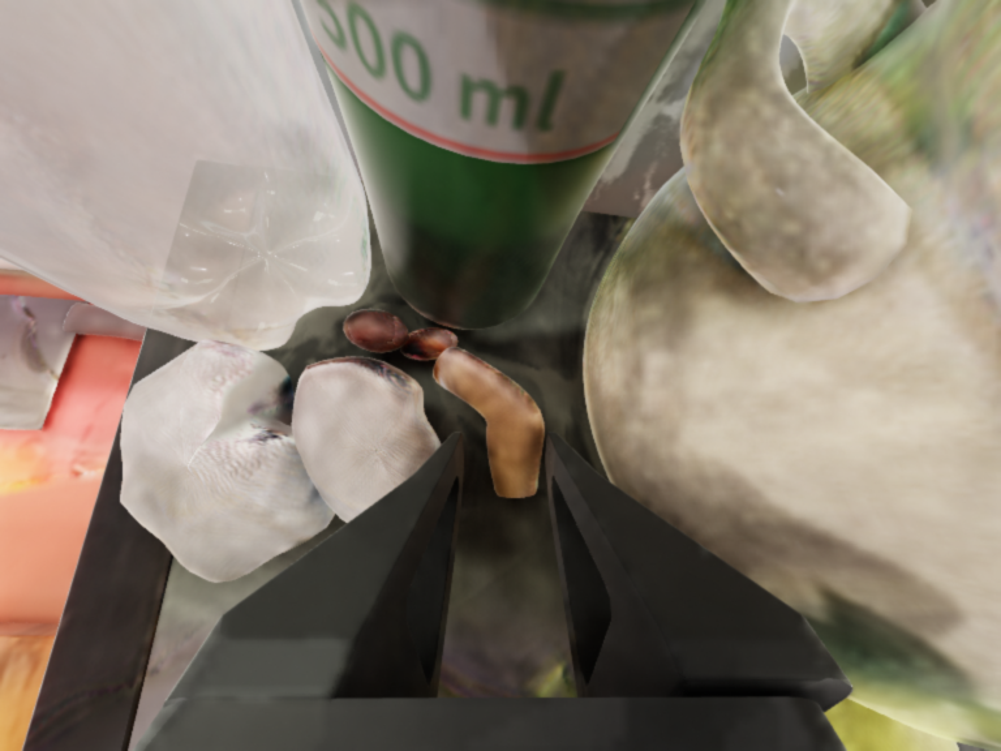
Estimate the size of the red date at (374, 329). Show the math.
Actual size ≈ 2.2 cm
Opposite edges: (344, 326), (407, 334)
Size in pixels = √((407 - 344)² + (334 - 326)²) = 64 px
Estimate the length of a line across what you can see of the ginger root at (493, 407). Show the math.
Actual size ≈ 5.7 cm
Opposite edges: (462, 349), (536, 486)
Size in pixels = √((536 - 462)² + (486 - 349)²) = 156 px
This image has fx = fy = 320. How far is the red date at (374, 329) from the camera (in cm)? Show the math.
Depth = focal length × actual size / size in pixels = 320 × 2.2 / 64 = 11.0 cm
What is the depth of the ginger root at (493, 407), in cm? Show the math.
Depth = focal length × actual size / size in pixels = 320 × 5.7 / 156 = 11.7 cm
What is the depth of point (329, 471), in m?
0.09
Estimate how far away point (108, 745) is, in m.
0.09
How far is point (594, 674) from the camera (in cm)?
6.4
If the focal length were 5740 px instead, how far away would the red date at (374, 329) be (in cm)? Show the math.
Depth = focal length × actual size / size in pixels = 5740 × 2.2 / 64 = 197.3 cm
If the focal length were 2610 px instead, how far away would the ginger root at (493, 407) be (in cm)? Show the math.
Depth = focal length × actual size / size in pixels = 2610 × 5.7 / 156 = 95.4 cm
